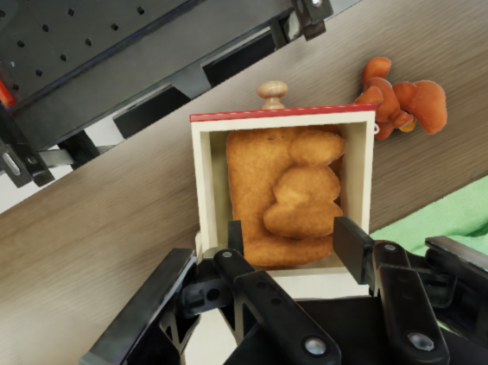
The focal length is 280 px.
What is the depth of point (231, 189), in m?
0.23
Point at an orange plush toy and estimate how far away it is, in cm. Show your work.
Pixel: (433, 112)
Endpoints: (363, 88), (442, 128)
Size in the image = sqrt((442 - 363)^2 + (128 - 88)^2) = 89 px
Physical size: about 7.0 cm
Depth = focal length * physical size / size in the image = 280 * 7.0 / 89 = 22.0 cm
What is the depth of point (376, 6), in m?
0.25
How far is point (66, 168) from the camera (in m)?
0.99
